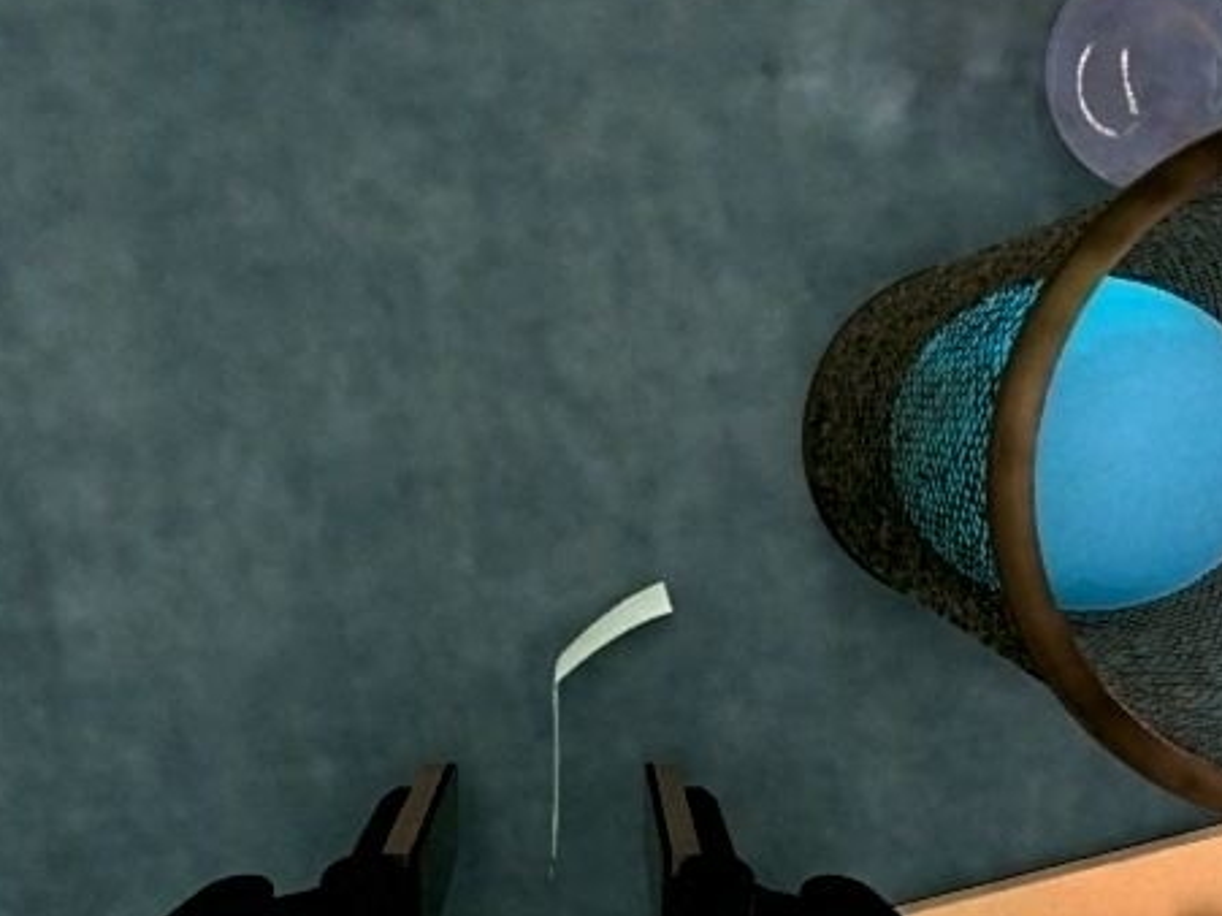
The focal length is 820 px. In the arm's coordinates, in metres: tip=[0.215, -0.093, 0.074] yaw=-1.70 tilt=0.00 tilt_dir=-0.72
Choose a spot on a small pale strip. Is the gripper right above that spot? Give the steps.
Small pale strip: at (648, 597)
Where the gripper would land: (554, 766)
Offset right in the picture ≈ 0.022 m
Offset up in the picture ≈ 0.042 m
Picture right, in the arm's axes = (cos(yaw), sin(yaw)) = (cos(-1.70), sin(-1.70)) = (-0.129, -0.992)
Picture up, in the arm's axes = (-sin(yaw), cos(yaw)) = (0.992, -0.129)
Move = offset right · picture right + offset up · picture up = 0.022 · (-0.129, -0.992) + 0.042 · (0.992, -0.129) = (0.039, -0.027) m
New position = tip + move = (0.215, -0.093) + (0.039, -0.027) = (0.254, -0.120) m
Length of the move = √(0.039² + (-0.027)²) = 0.047 m
Lined up (within 0.02 m)? 0.047 ≥ 0.02, so no
